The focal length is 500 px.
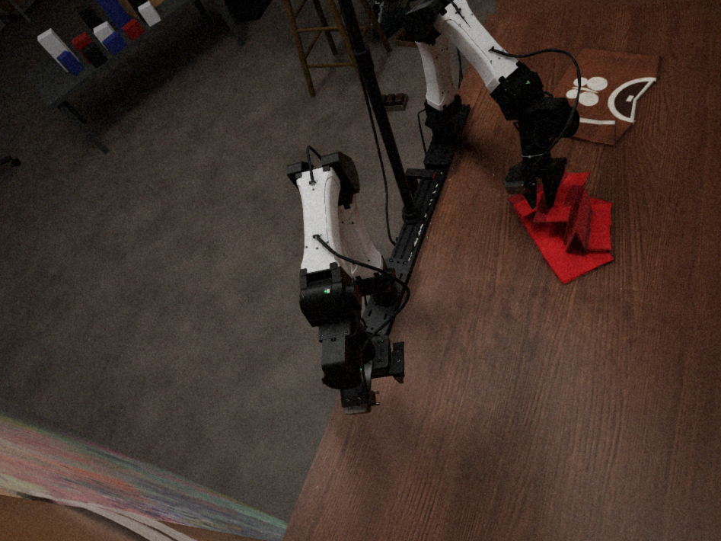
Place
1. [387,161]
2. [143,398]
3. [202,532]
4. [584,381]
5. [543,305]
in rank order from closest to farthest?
1. [202,532]
2. [584,381]
3. [543,305]
4. [143,398]
5. [387,161]

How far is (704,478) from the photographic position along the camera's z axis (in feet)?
2.735

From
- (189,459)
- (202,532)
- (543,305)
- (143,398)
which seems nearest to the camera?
(202,532)

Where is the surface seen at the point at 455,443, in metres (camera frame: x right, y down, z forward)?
(0.188, 0.342, 0.987)

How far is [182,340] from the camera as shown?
2.331m

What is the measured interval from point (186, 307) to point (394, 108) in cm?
148.2

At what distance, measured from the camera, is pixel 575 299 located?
3.493 ft

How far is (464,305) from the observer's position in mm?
1138

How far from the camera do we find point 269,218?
101.27 inches

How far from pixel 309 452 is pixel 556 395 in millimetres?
1137

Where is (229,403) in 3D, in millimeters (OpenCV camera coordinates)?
(-544, 552, 2075)

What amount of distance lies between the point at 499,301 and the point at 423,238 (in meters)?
0.259

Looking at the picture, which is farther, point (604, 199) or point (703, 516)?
point (604, 199)

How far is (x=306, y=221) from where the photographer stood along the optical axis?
2.562 ft

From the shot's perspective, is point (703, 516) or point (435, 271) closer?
point (703, 516)

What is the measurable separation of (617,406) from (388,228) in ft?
2.013

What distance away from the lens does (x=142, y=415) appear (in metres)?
2.181

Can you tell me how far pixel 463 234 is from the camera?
1.240m

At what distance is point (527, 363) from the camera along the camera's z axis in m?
1.025

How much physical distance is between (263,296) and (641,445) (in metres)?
1.725

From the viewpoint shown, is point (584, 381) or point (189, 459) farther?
point (189, 459)

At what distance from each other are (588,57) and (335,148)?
4.938 feet

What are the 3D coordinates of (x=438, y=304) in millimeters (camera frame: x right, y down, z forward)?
(181, 78, 1160)
